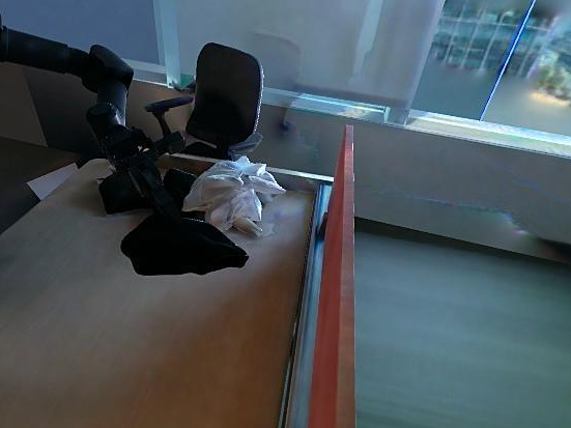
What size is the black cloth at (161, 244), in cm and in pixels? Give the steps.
Actual span ≈ 24.3 cm
Edges: (120, 244), (237, 244)
Span in pixels = 237 - 120 = 117 px
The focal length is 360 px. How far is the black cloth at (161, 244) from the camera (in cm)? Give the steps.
Distance from the camera = focal length * actual span / span in pixels = 360 * 24.3 / 117 = 74.8 cm
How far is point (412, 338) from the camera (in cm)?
175.9
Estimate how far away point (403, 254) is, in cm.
223.7
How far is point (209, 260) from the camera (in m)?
0.756
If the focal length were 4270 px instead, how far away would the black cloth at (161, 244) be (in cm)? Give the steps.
Distance from the camera = focal length * actual span / span in pixels = 4270 * 24.3 / 117 = 886.8 cm
